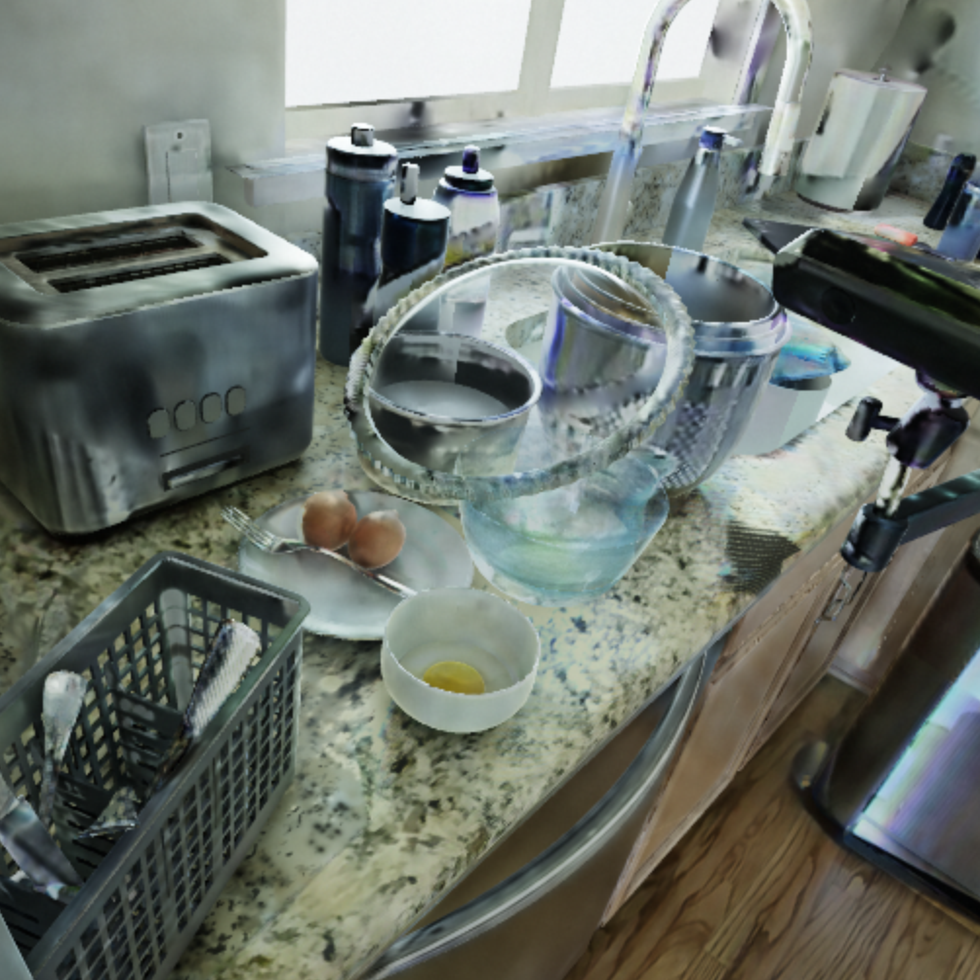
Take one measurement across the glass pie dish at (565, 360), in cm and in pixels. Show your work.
Actual size ≈ 28.6 cm
Edge pixels: (345, 422), (689, 324)
Size in the image = √((689 − 345)² + (422 − 324)²) = 358 px
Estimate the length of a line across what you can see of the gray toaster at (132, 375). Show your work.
Actual size ≈ 25.5 cm
Edge pixels: (112, 211), (150, 516)
Size in the image = √((150 − 112)² + (516 − 211)²) = 307 px
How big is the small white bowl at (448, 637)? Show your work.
Actual size ≈ 10.4 cm
Edge pixels: (382, 644), (536, 675)
Size in the image = √((536 − 382)² + (675 − 644)²) = 157 px
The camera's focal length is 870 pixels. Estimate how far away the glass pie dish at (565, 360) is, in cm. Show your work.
Distance = focal length × actual size / size in the image = 870 × 28.6 / 358 = 69.5 cm
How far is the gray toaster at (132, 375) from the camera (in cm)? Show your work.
Distance = focal length × actual size / size in the image = 870 × 25.5 / 307 = 72.3 cm
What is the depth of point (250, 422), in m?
0.746
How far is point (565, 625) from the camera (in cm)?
70.7
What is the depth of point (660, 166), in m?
1.494
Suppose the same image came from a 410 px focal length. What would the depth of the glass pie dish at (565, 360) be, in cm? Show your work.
Distance = focal length × actual size / size in the image = 410 × 28.6 / 358 = 32.8 cm
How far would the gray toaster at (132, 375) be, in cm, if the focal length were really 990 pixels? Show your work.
Distance = focal length × actual size / size in the image = 990 × 25.5 / 307 = 82.2 cm
